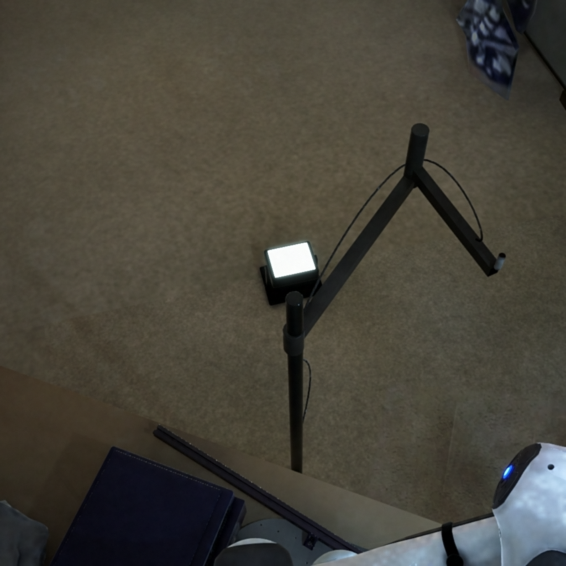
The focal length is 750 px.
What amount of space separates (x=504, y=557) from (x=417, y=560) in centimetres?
14.7

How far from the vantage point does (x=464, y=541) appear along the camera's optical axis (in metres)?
0.79

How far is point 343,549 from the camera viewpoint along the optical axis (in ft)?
5.22

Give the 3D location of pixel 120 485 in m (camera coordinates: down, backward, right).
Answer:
(0.423, -1.571, -0.340)

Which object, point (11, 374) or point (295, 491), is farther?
point (11, 374)

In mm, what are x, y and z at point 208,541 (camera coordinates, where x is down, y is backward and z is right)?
(521, -1508, -151)

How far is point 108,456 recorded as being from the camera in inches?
63.34

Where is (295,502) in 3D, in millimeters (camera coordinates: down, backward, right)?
(493, -1681, 28)

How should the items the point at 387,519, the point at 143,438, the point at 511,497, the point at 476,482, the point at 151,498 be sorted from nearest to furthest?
1. the point at 511,497
2. the point at 151,498
3. the point at 387,519
4. the point at 143,438
5. the point at 476,482

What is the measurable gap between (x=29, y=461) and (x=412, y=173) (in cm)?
109.6

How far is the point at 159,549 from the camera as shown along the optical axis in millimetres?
1498

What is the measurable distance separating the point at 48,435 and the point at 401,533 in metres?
0.85

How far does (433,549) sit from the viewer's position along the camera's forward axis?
79.5 cm

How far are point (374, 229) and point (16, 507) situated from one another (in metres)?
1.03

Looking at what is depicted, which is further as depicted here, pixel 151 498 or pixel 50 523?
pixel 50 523

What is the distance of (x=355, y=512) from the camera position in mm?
1668

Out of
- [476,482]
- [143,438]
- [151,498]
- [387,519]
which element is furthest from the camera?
[476,482]

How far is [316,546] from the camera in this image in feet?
5.31

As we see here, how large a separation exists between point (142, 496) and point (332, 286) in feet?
2.11

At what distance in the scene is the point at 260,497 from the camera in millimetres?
1654

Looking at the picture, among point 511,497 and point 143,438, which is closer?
point 511,497

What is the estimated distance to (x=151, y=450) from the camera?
1.75 m

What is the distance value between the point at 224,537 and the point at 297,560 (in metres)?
0.17
